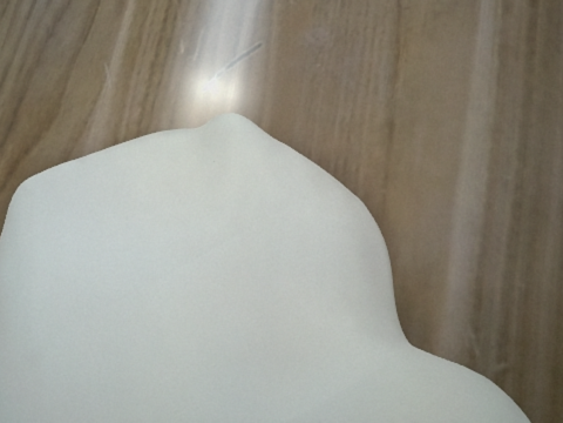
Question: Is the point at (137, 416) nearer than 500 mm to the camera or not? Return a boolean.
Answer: true

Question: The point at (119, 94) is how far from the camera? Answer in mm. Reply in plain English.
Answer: The point at (119, 94) has a depth from the camera of 348 mm.

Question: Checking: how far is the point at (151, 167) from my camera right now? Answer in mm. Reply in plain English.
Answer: The point at (151, 167) sits 320 mm from the camera.

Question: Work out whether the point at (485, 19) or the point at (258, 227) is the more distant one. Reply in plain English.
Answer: Seen from the camera, of the point at (485, 19) and the point at (258, 227) the further one is the point at (485, 19).

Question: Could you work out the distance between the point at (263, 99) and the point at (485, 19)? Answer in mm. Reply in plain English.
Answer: The vector from the point at (263, 99) to the point at (485, 19) has a length of 118 mm.

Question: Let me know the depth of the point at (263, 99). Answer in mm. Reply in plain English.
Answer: In camera coordinates, the point at (263, 99) has a depth of 348 mm.

